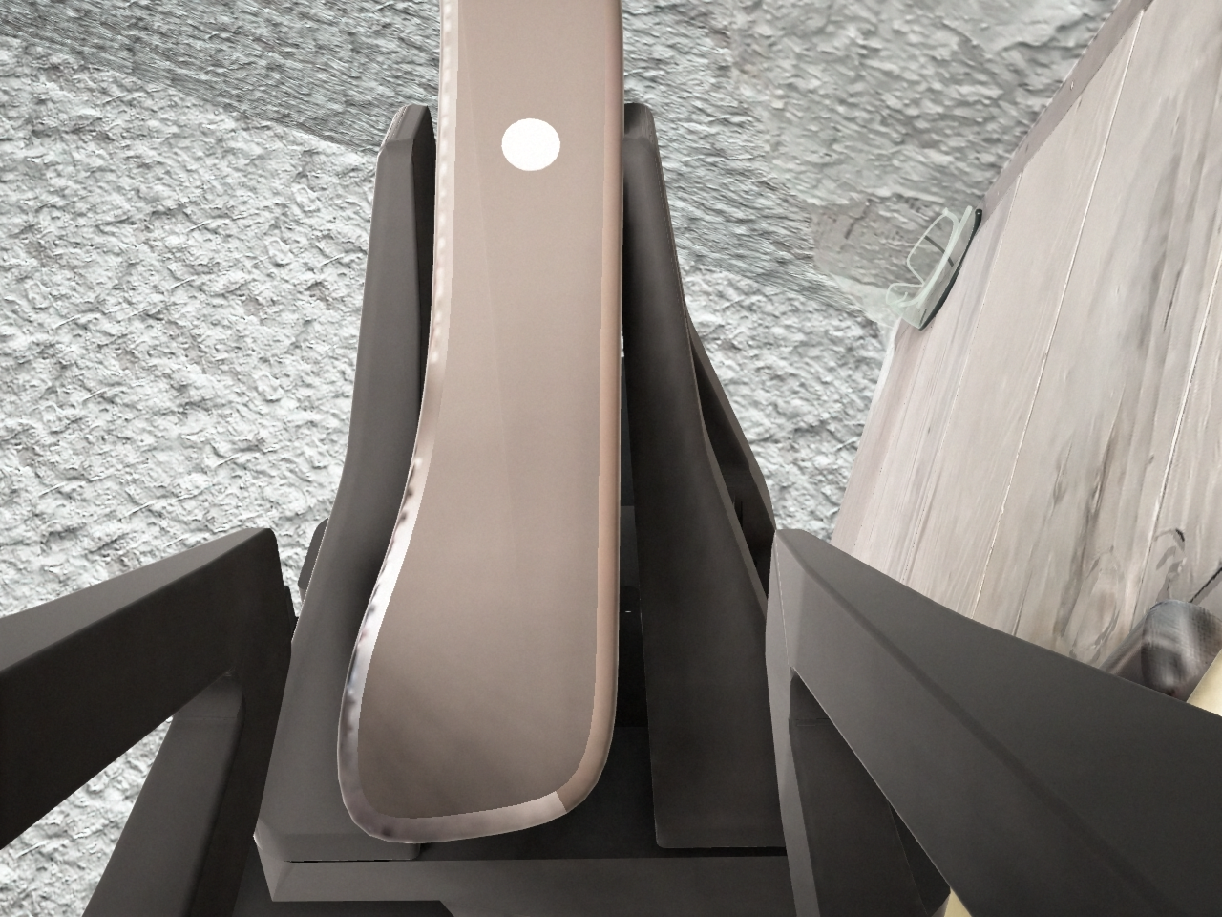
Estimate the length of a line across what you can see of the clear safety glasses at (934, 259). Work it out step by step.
True size: about 4.5 cm
Opposite edges: (913, 247), (958, 274)
Size in the image = sqrt((958 - 913)^2 + (274 - 247)^2) = 52 px
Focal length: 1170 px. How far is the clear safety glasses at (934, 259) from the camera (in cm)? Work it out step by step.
Distance = focal length * true size / size in the image = 1170 * 4.5 / 52 = 101.2 cm
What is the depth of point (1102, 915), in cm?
4.3
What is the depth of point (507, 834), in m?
0.137
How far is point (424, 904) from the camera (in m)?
0.154
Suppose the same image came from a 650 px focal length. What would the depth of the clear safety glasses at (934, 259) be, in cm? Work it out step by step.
Distance = focal length * true size / size in the image = 650 * 4.5 / 52 = 56.2 cm
